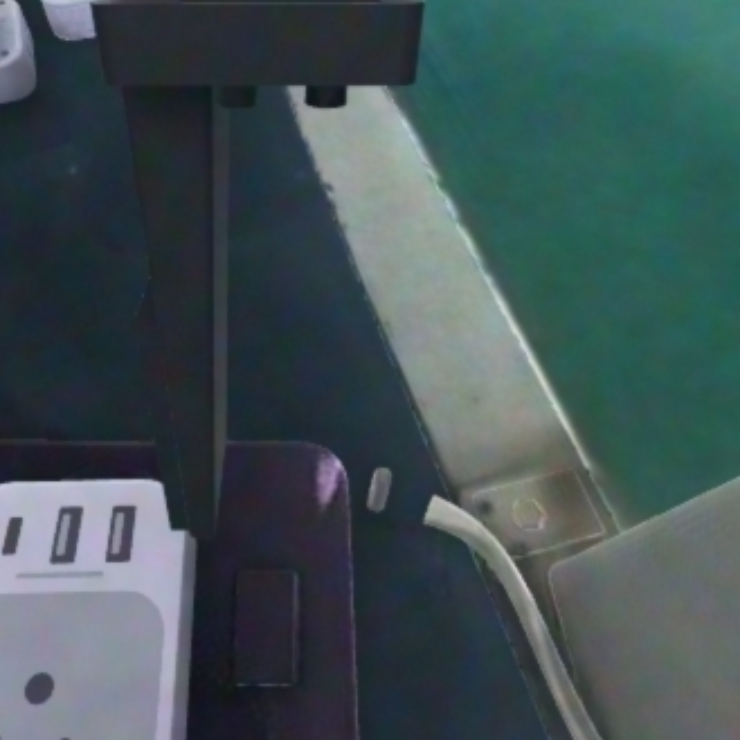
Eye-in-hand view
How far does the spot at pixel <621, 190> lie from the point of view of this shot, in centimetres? It's about 31.8 centimetres away.
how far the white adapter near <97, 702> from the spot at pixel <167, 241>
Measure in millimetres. They're about 110 millimetres apart.
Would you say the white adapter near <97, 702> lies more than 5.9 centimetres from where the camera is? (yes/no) Yes
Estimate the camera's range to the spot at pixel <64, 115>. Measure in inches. About 11.6 inches from the camera.
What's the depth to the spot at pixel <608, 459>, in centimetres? About 24.9 centimetres from the camera.
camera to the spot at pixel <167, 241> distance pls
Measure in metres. It's roughly 0.066 metres from the lens.
